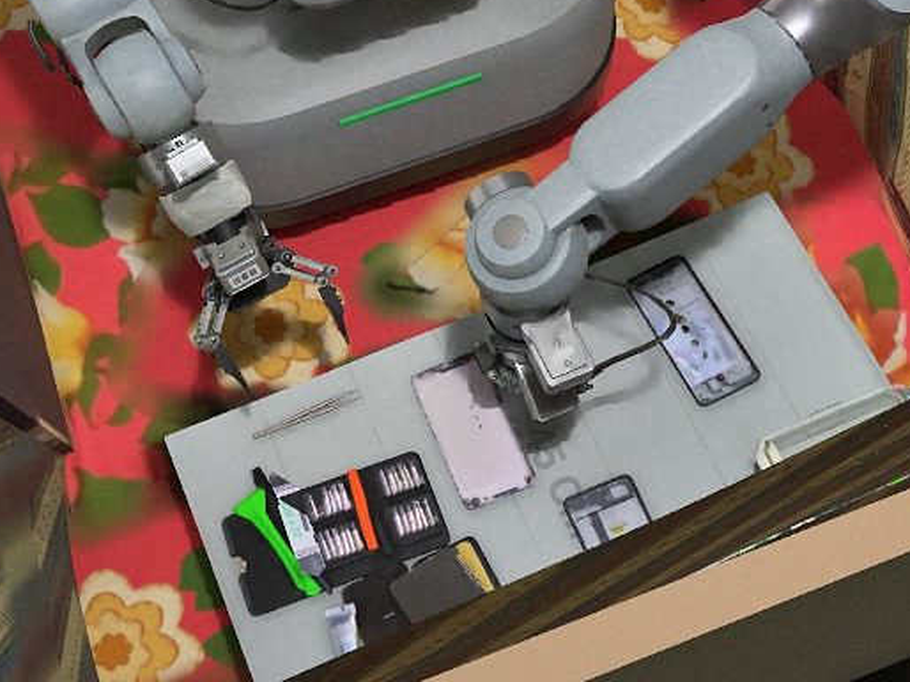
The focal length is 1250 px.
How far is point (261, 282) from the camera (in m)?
1.15
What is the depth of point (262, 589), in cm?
119.5
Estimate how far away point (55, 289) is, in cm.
149.8
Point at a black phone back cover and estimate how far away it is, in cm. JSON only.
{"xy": [367, 597], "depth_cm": 118.9}
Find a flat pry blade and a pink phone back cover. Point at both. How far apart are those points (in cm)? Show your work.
Flat pry blade: pixel (305, 542), depth ≈ 120.7 cm
Pink phone back cover: pixel (480, 475), depth ≈ 123.3 cm
Gap across the image ≈ 18.0 cm
Depth gap = 123.3 - 120.7 = 2.6 cm
Straight-line distance = √(gap across the image² + depth gap²) = √(18.0² + 2.6²) = 18.2 cm
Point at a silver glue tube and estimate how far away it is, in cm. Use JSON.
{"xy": [340, 642], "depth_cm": 116.2}
